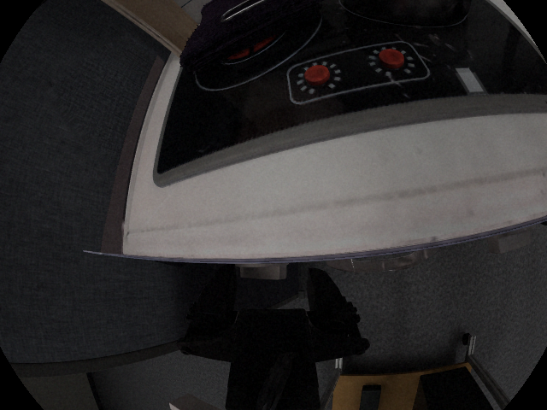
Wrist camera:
Operator: To grab the spot at pixel (172, 20), do I steer left or right?
Robot: left
Operator: To center the spot at pixel (167, 86) on the gripper's axis, what sideways and vertical motion is required? [inches] Count right and down as positive.
Robot: (-4.1, -6.0)
Operator: Along the direction of approach, how far does the spot at pixel (167, 86) lie ahead of the tips? [inches]
Robot: 3.2
Operator: The spot at pixel (182, 99), left or right of the fingertips, and how much? [inches] Count right as positive.
Robot: -2.7
Operator: Need depth of the spot at pixel (182, 99) from the camera. [inches]
Robot: 5.5
